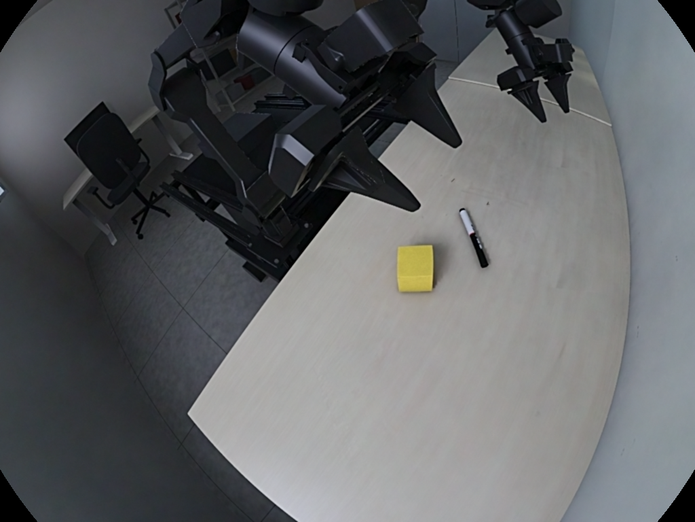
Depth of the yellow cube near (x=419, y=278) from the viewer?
From the viewpoint of this photo, the yellow cube near (x=419, y=278) is 452 millimetres away.
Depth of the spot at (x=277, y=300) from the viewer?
From the viewpoint of this photo, the spot at (x=277, y=300) is 553 millimetres away.
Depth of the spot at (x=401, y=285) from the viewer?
From the viewpoint of this photo, the spot at (x=401, y=285) is 482 millimetres away.
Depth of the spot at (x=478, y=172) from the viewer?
From the viewpoint of this photo, the spot at (x=478, y=172) is 618 millimetres away.
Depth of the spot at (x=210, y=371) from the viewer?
From the viewpoint of this photo, the spot at (x=210, y=371) is 1298 millimetres away.
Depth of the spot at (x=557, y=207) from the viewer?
From the viewpoint of this photo, the spot at (x=557, y=207) is 513 millimetres away.
